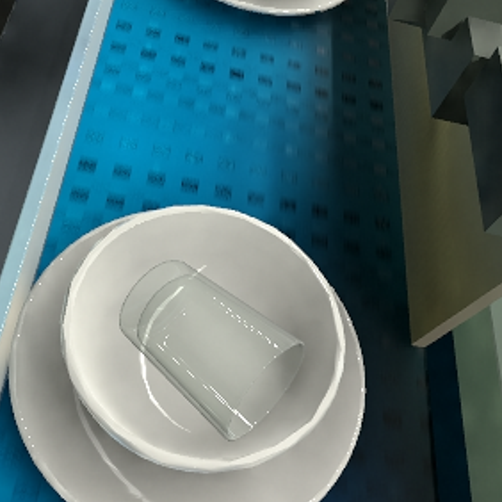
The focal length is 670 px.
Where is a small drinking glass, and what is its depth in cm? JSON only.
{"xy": [202, 360], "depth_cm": 25.1}
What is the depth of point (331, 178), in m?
0.40
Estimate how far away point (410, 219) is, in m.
0.37
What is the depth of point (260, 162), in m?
0.39
